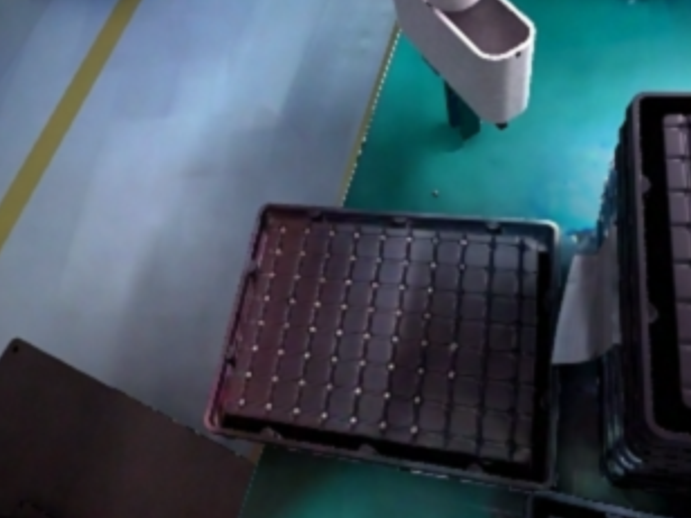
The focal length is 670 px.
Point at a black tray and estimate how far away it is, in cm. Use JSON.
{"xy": [492, 429], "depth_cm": 51.9}
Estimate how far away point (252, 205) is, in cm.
156.4
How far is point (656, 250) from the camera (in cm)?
42.1
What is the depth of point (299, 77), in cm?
173.0
